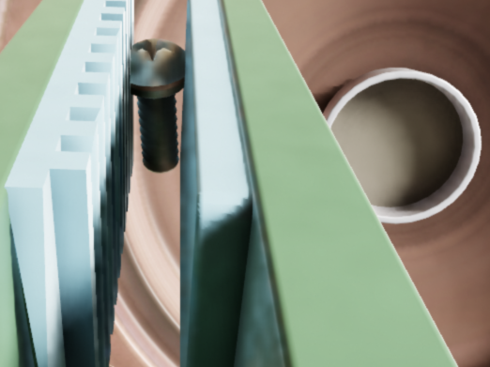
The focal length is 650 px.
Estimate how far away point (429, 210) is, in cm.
15.9
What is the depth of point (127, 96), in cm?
6.8
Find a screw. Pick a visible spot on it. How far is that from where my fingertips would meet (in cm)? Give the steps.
Where the fingertips would meet: at (155, 74), depth ≈ 7.8 cm
Screw: at (160, 129), depth ≈ 7.7 cm
Forward = object depth - fingertip depth = 7.7 - 7.8 = -0.1 cm
Right of the fingertips ≈ 0.1 cm
Down from the fingertips ≈ 0.7 cm
Straight-line distance = √(forward² + right² + down²) = √((-0.1)² + 0.1² + 0.7²) = 0.7 cm
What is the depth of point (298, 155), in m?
0.037
